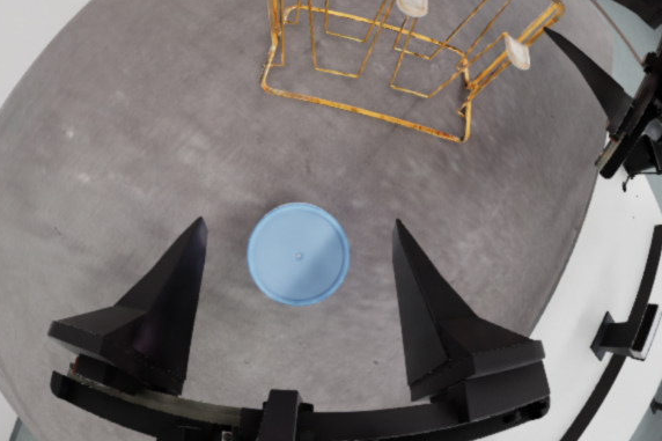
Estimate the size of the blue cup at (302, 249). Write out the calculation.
True size ≈ 5.6 cm
Opposite edges: (261, 291), (334, 218)
Apparent size = sqrt((334 - 261)^2 + (291 - 218)^2) = 103 px
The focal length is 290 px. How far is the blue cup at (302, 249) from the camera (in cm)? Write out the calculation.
Depth = focal length * true size / apparent size = 290 * 5.6 / 103 = 15.8 cm
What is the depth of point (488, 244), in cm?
27.4
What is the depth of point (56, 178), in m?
0.25
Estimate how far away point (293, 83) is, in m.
0.29
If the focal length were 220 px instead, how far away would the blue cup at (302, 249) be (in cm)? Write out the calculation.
Depth = focal length * true size / apparent size = 220 * 5.6 / 103 = 12.0 cm
